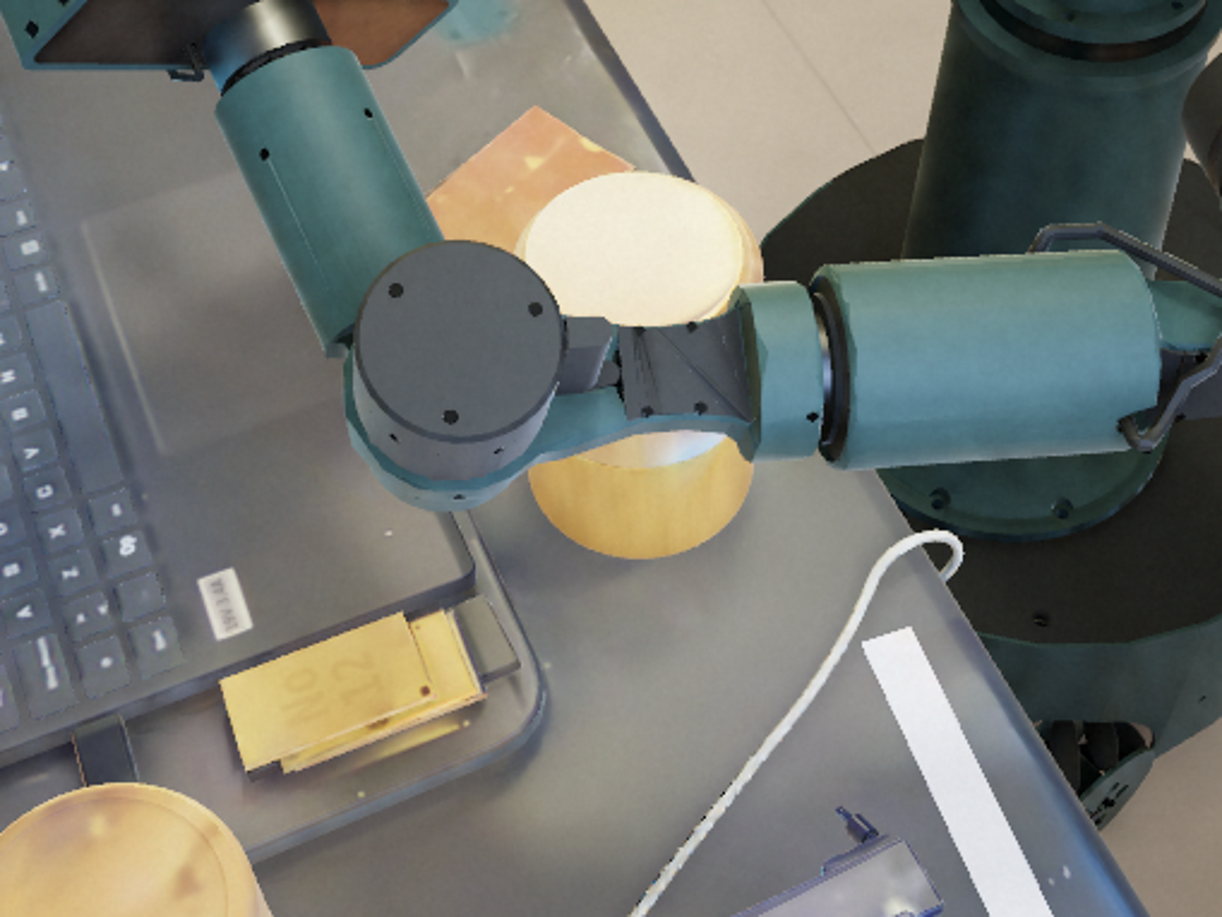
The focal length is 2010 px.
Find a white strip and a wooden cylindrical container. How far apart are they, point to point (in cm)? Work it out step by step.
White strip: at (971, 798), depth: about 69.1 cm
Wooden cylindrical container: at (690, 505), depth: about 72.4 cm
Gap in the image plane: about 13.8 cm
Depth gap = 72.4 - 69.1 = 3.3 cm
Straight-line distance = sqrt(gap in the image plane^2 + depth gap^2) = sqrt(13.8^2 + 3.3^2) = 14.2 cm
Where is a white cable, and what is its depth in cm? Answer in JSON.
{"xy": [721, 802], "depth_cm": 68.8}
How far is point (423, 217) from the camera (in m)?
0.591
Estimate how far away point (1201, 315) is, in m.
0.581
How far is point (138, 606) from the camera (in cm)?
70.1
